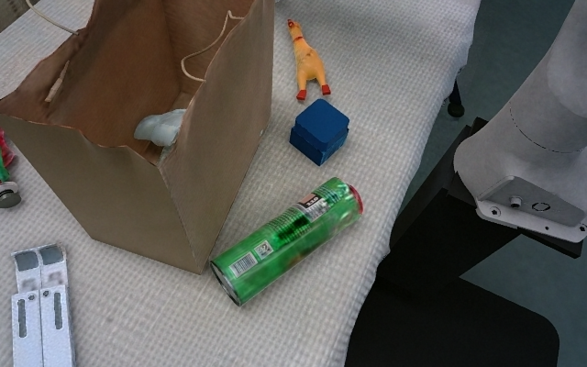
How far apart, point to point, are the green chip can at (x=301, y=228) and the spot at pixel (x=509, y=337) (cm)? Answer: approximately 89.1 centimetres
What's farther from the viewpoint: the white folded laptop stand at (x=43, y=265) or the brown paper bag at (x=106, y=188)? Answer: the white folded laptop stand
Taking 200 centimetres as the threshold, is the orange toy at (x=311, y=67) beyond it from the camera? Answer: no
